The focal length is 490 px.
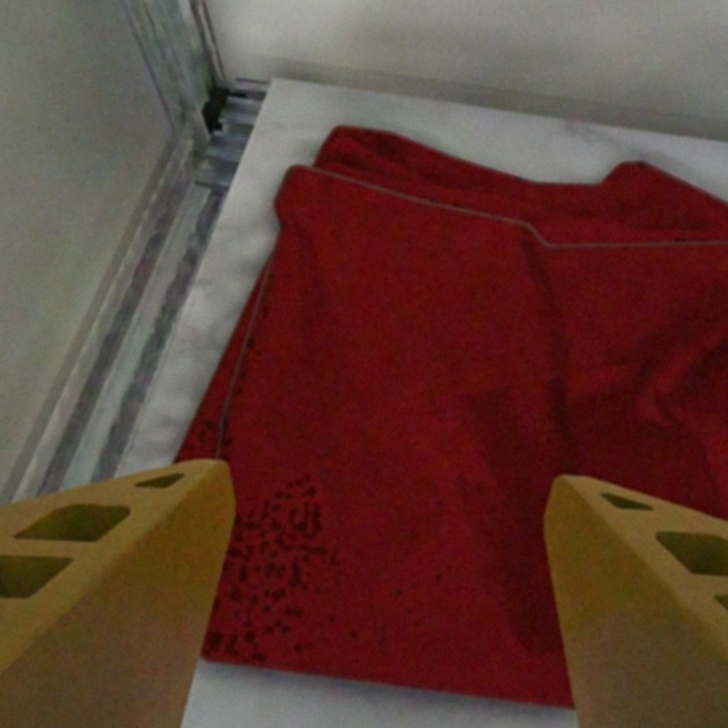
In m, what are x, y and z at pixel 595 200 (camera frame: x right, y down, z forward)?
(0.119, -0.083, 0.251)

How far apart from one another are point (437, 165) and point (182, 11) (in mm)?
153

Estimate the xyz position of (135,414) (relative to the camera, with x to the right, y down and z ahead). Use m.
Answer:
(-0.108, 0.024, 0.237)

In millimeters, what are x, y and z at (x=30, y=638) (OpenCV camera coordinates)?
(-29, 24, 44)

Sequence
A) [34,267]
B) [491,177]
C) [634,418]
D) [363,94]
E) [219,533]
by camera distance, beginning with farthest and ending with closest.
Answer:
1. [363,94]
2. [491,177]
3. [34,267]
4. [634,418]
5. [219,533]

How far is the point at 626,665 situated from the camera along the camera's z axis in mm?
60

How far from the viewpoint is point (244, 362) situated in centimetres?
21.1

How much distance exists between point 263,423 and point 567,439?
12.2 cm

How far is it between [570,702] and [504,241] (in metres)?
0.188

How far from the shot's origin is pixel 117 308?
0.279 m

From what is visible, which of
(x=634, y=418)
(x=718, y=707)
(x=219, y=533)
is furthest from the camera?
(x=634, y=418)

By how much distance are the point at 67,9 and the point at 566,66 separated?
0.817 ft

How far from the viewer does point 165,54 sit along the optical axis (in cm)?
29.3

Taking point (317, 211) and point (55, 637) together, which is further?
point (317, 211)

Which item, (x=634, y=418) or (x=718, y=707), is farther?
(x=634, y=418)

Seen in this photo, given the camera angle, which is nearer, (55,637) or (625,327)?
(55,637)

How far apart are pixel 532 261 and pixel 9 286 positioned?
23.4 centimetres

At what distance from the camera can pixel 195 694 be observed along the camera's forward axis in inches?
6.54

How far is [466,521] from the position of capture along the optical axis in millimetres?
183

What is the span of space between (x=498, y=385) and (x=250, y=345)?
0.350ft

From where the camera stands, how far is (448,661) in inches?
6.42

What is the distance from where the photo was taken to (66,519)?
0.069 meters

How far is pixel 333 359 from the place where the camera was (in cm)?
21.1
